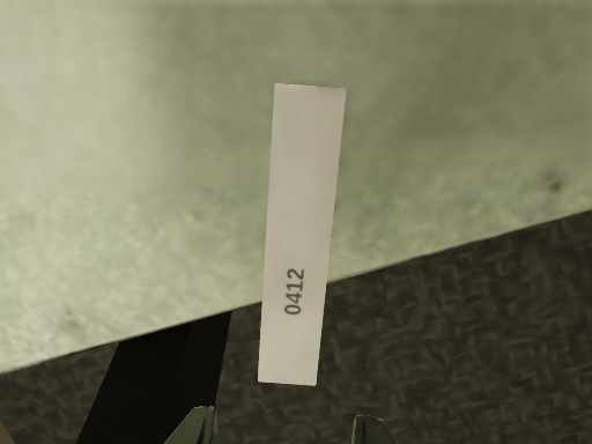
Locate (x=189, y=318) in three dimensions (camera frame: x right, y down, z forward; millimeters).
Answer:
(-21, 19, 134)

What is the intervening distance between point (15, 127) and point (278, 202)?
0.047 meters

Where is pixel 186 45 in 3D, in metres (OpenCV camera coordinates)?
(-0.018, -0.029, 0.111)

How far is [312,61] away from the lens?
11.2cm

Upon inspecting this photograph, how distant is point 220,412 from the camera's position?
5.412 feet

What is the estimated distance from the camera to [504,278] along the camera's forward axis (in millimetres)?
1480

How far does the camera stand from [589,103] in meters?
0.114

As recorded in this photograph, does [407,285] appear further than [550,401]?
No

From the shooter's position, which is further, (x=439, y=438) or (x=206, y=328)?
(x=439, y=438)

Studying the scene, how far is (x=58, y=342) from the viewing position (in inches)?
5.38

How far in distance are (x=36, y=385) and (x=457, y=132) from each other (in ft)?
5.547

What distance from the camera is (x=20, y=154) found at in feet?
0.393

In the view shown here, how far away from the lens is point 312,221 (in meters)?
0.124

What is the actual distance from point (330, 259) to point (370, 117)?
0.028 m

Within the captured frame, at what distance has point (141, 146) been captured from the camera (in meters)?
0.119

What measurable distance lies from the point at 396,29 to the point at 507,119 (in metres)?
0.025

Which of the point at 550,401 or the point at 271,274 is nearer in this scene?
the point at 271,274
